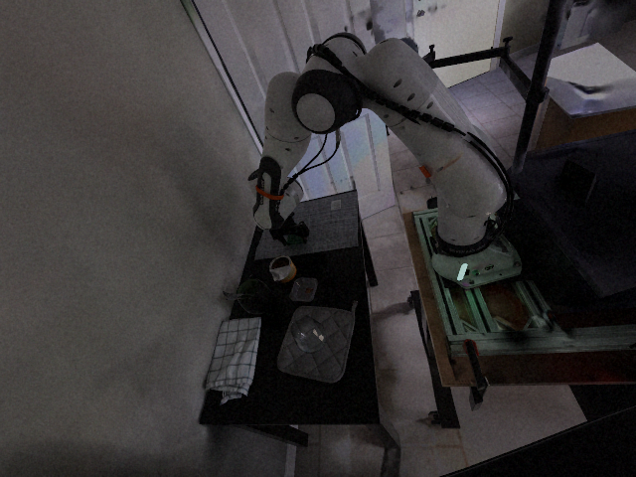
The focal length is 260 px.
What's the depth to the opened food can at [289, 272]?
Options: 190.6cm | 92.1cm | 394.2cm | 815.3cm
92.1cm
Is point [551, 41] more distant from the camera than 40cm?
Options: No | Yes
Yes
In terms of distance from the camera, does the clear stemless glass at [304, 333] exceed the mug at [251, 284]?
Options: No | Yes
No
